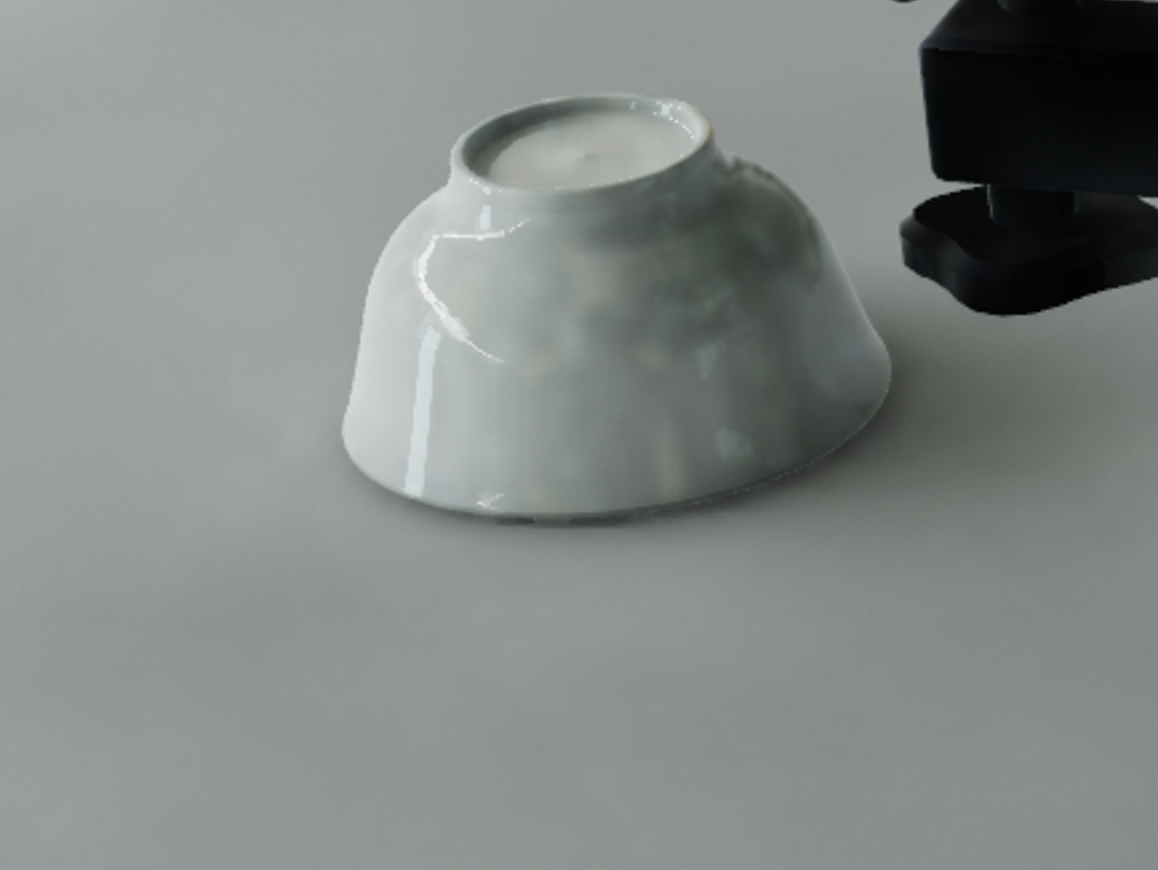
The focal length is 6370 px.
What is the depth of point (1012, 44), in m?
0.799
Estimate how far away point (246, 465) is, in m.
1.459
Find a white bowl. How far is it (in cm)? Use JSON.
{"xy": [580, 246], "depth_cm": 141.4}
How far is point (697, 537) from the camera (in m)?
1.395
